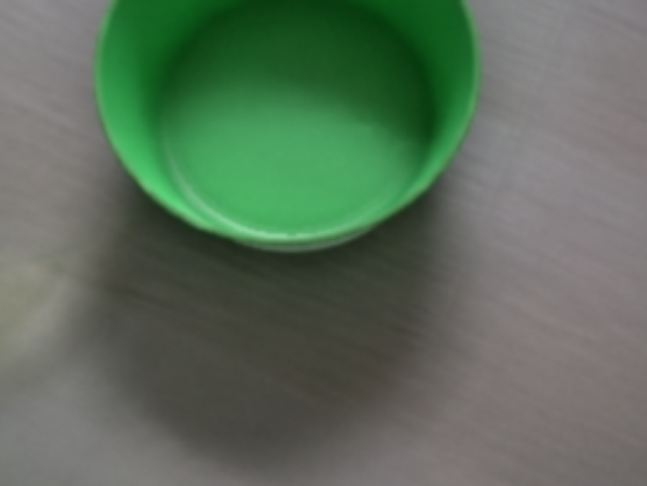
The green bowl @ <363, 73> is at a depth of 69cm.
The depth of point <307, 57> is 69cm.
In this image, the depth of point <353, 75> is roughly 69cm.
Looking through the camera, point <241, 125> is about 68cm away.
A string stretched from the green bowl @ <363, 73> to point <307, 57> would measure 2cm.
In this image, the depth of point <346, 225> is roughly 67cm.
